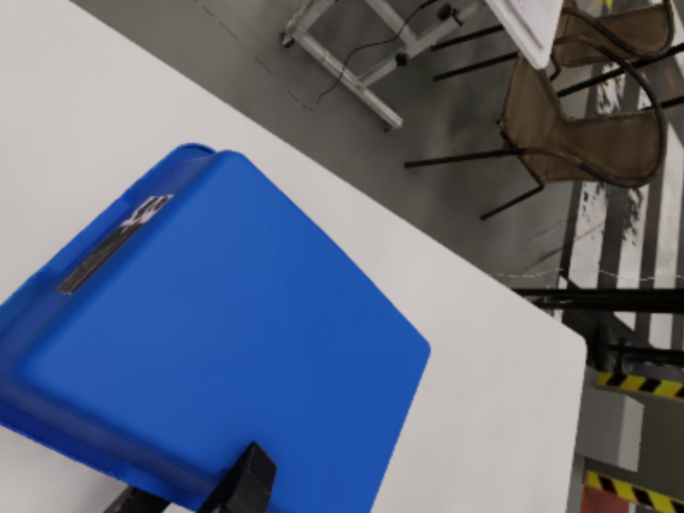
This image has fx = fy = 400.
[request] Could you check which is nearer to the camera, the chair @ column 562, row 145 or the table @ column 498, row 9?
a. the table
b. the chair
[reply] a
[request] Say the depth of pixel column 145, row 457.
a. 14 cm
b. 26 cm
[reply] b
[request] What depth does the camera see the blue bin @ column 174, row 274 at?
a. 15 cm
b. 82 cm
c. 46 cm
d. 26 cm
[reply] d
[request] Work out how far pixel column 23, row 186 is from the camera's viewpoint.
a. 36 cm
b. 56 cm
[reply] a
